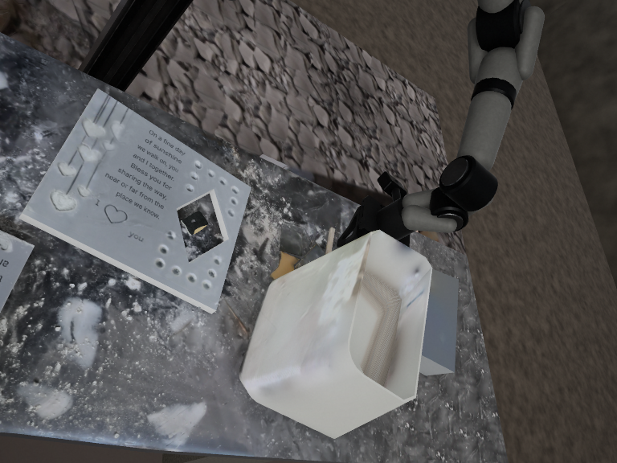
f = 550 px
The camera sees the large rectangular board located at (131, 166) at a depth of 792 mm.
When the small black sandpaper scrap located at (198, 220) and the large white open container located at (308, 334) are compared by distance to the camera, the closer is the large white open container.
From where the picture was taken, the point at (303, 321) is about 728 mm away.
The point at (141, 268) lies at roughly 737 mm from the camera.
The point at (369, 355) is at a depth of 753 mm.
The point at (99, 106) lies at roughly 798 mm from the camera.
